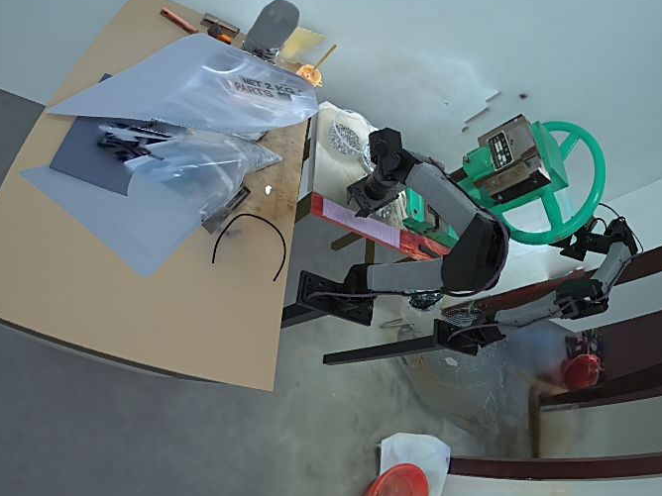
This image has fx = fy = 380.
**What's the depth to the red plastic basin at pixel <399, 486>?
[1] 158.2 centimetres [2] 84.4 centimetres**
[1] 158.2 centimetres

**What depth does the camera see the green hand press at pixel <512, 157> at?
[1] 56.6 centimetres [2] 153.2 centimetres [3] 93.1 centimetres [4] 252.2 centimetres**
[3] 93.1 centimetres

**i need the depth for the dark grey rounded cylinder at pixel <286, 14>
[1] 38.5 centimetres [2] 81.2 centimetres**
[2] 81.2 centimetres

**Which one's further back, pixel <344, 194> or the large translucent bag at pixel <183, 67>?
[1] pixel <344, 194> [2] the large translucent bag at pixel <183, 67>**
[1] pixel <344, 194>

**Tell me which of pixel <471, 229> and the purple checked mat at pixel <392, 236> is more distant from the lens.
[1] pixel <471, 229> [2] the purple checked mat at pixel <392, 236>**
[2] the purple checked mat at pixel <392, 236>

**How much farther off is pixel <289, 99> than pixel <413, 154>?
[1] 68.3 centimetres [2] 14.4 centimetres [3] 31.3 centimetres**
[2] 14.4 centimetres

